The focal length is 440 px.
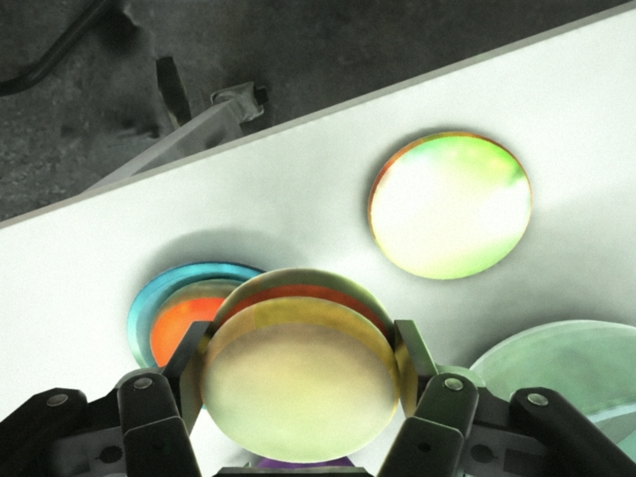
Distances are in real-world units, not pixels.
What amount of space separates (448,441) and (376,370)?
0.146 feet

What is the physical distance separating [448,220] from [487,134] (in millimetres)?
40

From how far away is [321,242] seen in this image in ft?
0.69

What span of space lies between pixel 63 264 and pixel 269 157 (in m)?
0.12

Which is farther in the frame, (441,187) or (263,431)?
(441,187)

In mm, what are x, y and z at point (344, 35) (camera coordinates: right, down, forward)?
(53, -410, 885)

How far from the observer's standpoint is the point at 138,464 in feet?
0.26

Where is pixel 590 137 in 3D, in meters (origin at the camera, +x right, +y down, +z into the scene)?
(0.117, -0.043, 0.187)

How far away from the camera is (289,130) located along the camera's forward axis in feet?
0.62

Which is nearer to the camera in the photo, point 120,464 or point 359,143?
point 120,464

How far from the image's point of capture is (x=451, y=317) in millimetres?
229

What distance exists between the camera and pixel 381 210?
193mm

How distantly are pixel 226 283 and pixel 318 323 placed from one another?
9.0 cm

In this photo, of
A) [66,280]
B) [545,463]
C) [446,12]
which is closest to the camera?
[545,463]

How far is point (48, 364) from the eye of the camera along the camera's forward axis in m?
0.25

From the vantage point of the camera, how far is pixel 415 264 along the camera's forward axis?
0.20m

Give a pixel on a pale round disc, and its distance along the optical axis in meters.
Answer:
(413, 220), 0.195 meters

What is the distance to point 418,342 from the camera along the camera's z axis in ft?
0.44
